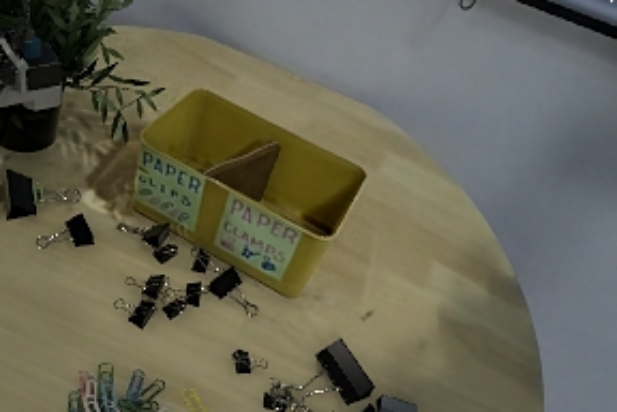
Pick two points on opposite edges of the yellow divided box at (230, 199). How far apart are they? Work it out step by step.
Physical size ≈ 15.6 cm
Opposite edges: (201, 250), (274, 122)
Apparent size = √((274 − 201)² + (250 − 122)²) = 147 px
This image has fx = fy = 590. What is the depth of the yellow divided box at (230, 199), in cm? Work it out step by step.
Depth = focal length × physical size / apparent size = 590 × 15.6 / 147 = 62.6 cm
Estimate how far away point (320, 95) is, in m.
0.896
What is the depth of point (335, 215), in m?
0.647
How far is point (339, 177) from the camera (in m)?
0.622
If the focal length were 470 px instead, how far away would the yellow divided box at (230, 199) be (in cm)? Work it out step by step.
Depth = focal length × physical size / apparent size = 470 × 15.6 / 147 = 49.9 cm
